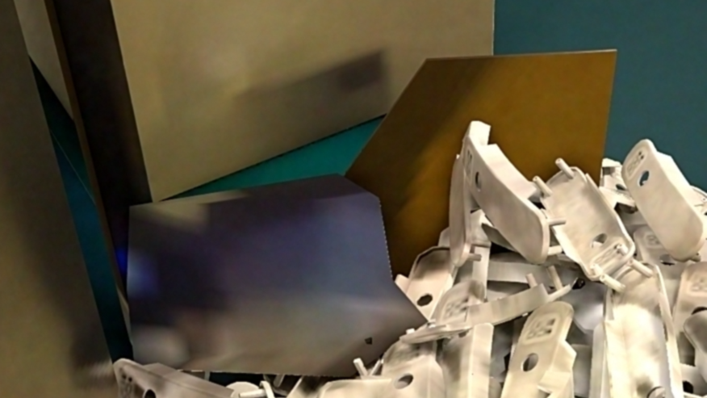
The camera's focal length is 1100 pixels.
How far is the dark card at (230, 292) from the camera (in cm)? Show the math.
True size ≈ 12.3 cm
Edge pixels: (128, 309), (390, 267)
Size in pixels = √((390 − 128)² + (309 − 267)²) = 265 px
Depth = focal length × true size / size in pixels = 1100 × 12.3 / 265 = 51.1 cm
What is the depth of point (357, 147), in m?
0.76
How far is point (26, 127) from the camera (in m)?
0.39
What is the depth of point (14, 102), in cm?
38.3
